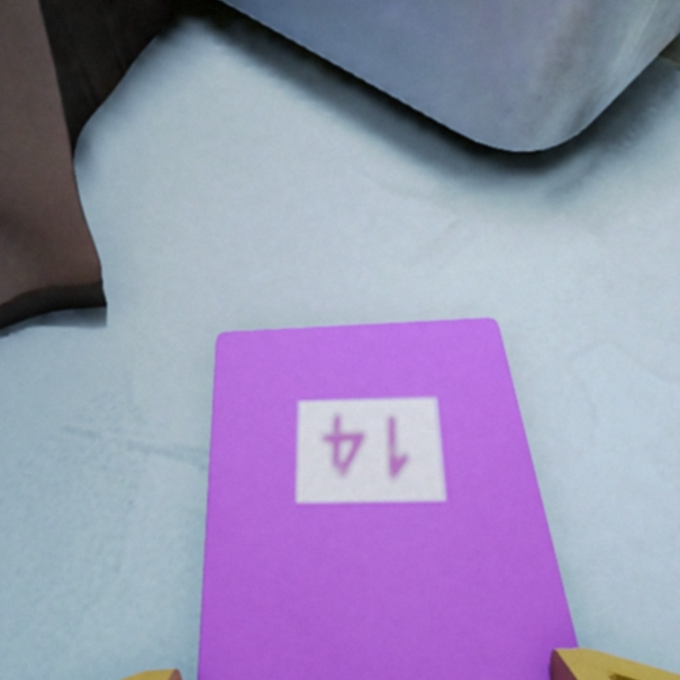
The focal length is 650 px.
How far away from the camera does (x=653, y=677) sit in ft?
0.25

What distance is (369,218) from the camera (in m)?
0.15

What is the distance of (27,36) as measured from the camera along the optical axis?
0.352ft

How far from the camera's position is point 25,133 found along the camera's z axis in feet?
0.37

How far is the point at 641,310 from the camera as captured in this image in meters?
0.13

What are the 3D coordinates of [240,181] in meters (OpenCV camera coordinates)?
(-0.024, -0.038, 0.153)

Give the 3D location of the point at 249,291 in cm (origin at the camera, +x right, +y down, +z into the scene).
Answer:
(-1.9, -1.0, 13.7)

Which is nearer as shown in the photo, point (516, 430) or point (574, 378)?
point (516, 430)

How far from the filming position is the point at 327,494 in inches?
3.99

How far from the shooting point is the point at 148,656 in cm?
10.4

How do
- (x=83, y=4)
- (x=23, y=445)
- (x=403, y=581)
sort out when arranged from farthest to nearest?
(x=83, y=4)
(x=23, y=445)
(x=403, y=581)

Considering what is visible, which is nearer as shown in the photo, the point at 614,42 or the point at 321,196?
the point at 614,42

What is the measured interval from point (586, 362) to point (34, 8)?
0.387 ft

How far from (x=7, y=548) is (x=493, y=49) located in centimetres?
12.7

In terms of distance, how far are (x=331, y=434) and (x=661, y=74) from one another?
0.445 ft

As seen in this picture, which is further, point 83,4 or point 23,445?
point 83,4

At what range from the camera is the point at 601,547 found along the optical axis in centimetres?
11.1

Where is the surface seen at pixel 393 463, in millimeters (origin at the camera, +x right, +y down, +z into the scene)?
(8, 19, 103)

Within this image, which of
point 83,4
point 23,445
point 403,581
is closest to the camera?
point 403,581

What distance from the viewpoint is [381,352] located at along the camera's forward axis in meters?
0.11

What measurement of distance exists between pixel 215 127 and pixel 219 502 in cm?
10.1

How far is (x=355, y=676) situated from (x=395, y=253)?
0.272ft

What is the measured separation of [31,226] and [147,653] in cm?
7.6
